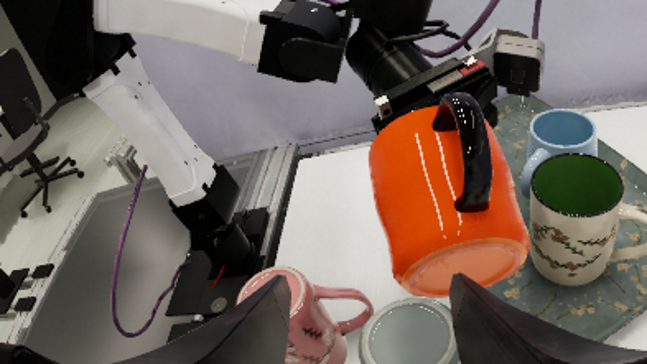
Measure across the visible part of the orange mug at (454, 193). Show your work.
Physical span ≈ 8.1 cm
Opposite edges: (377, 217), (511, 177)
Span in pixels = √((511 - 377)² + (217 - 177)²) = 140 px
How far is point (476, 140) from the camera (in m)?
0.202
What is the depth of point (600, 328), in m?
0.431
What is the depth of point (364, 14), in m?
0.357
